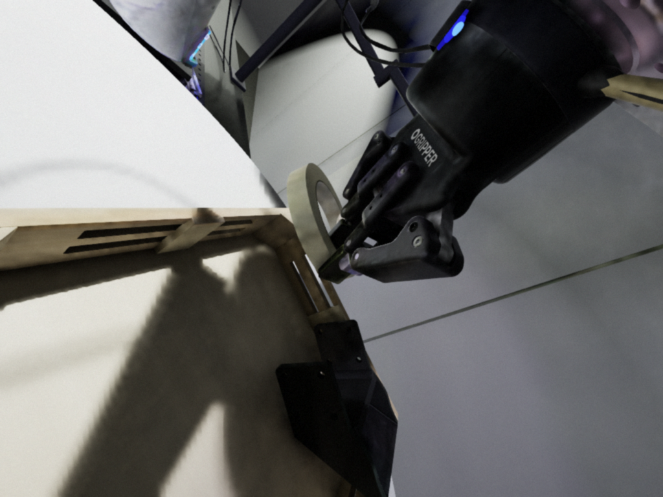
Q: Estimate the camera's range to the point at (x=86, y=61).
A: In camera coordinates, the point at (x=86, y=61) has a depth of 22 centimetres.
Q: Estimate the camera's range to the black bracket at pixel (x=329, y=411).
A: In camera coordinates, the black bracket at pixel (x=329, y=411) has a depth of 21 centimetres.
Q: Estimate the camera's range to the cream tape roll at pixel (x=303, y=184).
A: In camera coordinates, the cream tape roll at pixel (x=303, y=184) has a depth of 19 centimetres.
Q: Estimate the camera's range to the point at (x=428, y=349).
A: In camera coordinates, the point at (x=428, y=349) has a depth of 69 centimetres.
